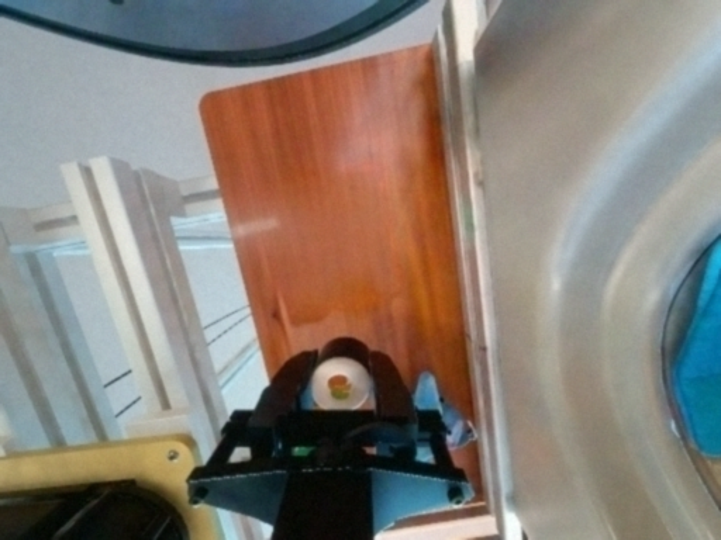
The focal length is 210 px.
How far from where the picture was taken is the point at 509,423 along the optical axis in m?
0.17

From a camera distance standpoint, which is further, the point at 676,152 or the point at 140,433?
the point at 140,433

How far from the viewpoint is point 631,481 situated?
4.21 inches

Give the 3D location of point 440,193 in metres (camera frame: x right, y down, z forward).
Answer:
(0.071, -0.069, 0.188)

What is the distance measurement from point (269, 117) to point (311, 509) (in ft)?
0.79

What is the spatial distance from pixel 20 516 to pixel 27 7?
11.82 inches

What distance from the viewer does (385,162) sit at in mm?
185

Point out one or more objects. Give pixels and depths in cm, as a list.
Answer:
- small short cylinder (337, 377): 11.6 cm

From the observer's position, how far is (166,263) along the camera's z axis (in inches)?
7.32

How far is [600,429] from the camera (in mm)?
114

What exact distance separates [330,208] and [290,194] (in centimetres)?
3.7

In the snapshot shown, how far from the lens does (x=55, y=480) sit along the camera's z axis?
0.17 metres

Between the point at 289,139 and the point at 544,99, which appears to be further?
the point at 289,139

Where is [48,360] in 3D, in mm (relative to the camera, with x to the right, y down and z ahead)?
(-305, 89, 206)

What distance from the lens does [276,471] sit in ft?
0.23

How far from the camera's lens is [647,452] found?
0.339 feet

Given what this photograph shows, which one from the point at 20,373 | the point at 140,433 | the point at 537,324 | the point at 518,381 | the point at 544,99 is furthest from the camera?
the point at 20,373

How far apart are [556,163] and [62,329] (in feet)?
1.61
